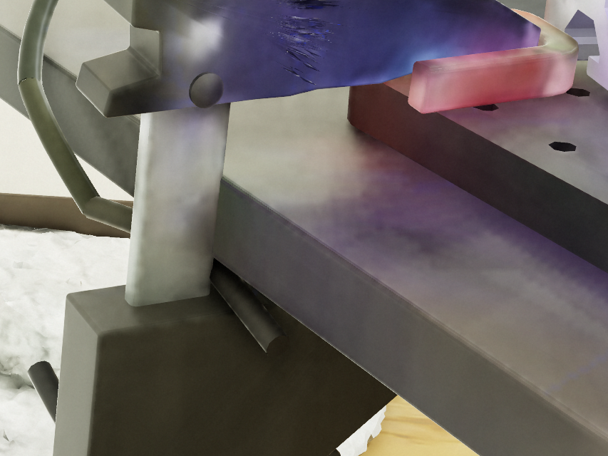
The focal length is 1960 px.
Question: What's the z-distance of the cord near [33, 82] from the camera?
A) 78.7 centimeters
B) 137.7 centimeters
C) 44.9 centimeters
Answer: C

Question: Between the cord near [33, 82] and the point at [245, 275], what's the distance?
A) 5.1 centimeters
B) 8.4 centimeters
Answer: B

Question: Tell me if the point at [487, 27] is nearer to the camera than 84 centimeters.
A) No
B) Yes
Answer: B

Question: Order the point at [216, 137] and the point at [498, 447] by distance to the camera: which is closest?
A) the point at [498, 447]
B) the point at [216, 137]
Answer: A

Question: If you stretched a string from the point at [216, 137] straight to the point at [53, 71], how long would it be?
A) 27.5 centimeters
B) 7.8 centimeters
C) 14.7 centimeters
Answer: B

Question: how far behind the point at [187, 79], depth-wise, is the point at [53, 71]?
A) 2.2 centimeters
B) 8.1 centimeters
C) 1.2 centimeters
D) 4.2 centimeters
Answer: B

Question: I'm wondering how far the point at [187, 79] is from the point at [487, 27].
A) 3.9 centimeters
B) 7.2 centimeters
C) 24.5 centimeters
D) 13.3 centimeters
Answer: B

